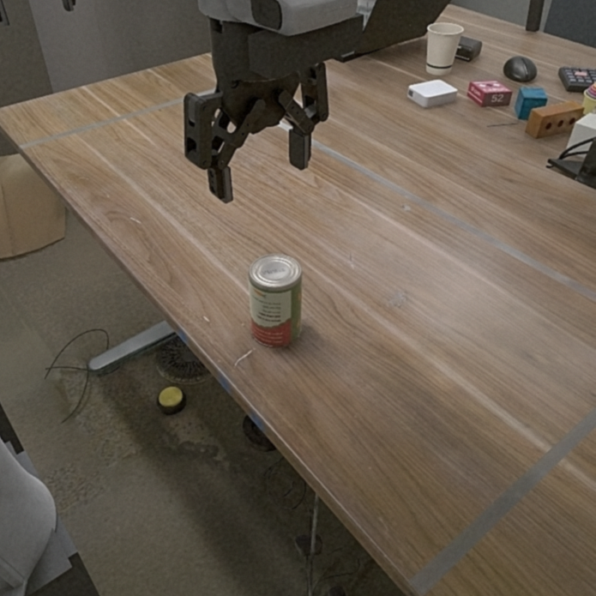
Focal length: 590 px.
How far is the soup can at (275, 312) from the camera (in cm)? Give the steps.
Real size ≈ 11.9 cm
Opposite edges: (275, 253), (275, 347)
Size in the image = 347 − 253 = 94 px
Depth = focal length × real size ÷ size in the image = 590 × 11.9 ÷ 94 = 74.7 cm
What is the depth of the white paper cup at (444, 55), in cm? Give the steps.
Real size ≈ 13.2 cm
Opposite edges: (444, 75), (445, 23)
Size in the image = √((445 − 444)² + (75 − 23)²) = 52 px
Depth = focal length × real size ÷ size in the image = 590 × 13.2 ÷ 52 = 149.8 cm
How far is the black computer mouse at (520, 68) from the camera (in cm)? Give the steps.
Real size ≈ 8.1 cm
Opposite edges: (503, 66), (537, 71)
Size in the image = √((537 − 503)² + (71 − 66)²) = 34 px
Depth = focal length × real size ÷ size in the image = 590 × 8.1 ÷ 34 = 140.6 cm
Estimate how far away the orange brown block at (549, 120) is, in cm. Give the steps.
Real size ≈ 11.4 cm
Opposite edges: (526, 125), (582, 114)
Size in the image = √((582 − 526)² + (125 − 114)²) = 57 px
Depth = focal length × real size ÷ size in the image = 590 × 11.4 ÷ 57 = 118.0 cm
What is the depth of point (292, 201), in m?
1.002
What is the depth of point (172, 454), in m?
1.632
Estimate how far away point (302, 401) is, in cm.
68.1
